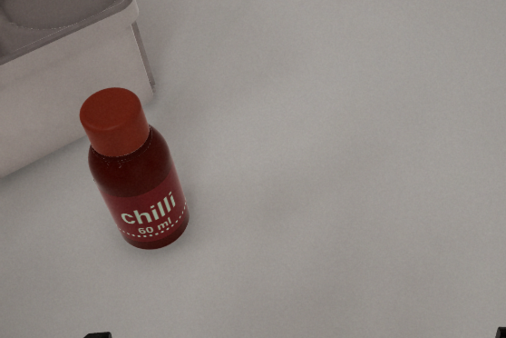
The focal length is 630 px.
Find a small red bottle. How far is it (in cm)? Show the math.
Pixel: (132, 187)
Edges: (105, 204), (178, 177)
Span in the image = √((178 − 105)² + (204 − 177)²) = 78 px
Real span ≈ 4.2 cm
Distance from the camera = focal length × real span / span in the image = 630 × 4.2 / 78 = 33.9 cm
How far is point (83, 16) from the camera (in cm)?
38.5
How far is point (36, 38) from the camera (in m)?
0.369
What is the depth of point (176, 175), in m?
0.351
